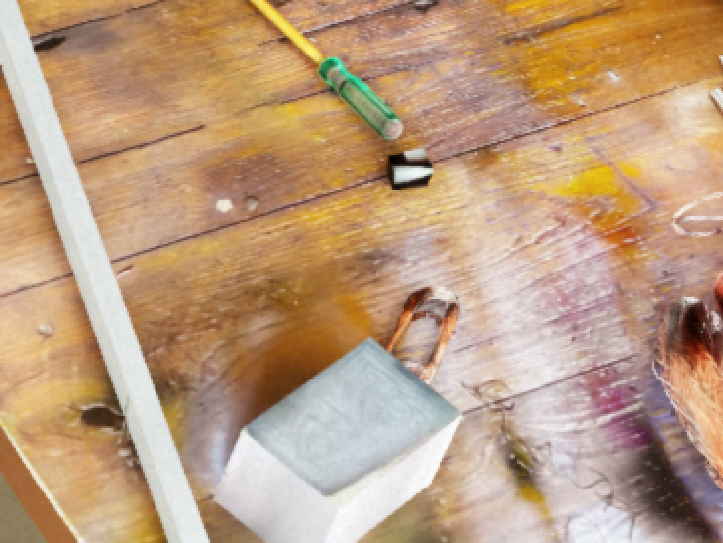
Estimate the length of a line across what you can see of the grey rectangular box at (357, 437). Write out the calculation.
True size ≈ 14.9 cm
Edge pixels: (245, 527), (426, 384)
Size in pixels = √((426 - 245)² + (527 - 384)²) = 231 px
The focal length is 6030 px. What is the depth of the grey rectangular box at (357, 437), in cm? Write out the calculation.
Distance = focal length × true size / size in pixels = 6030 × 14.9 / 231 = 388.9 cm
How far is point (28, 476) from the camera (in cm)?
383.9
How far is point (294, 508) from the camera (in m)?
3.829
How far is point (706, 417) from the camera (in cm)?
402.6
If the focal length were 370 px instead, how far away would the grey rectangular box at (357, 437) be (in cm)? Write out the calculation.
Distance = focal length × true size / size in pixels = 370 × 14.9 / 231 = 23.9 cm
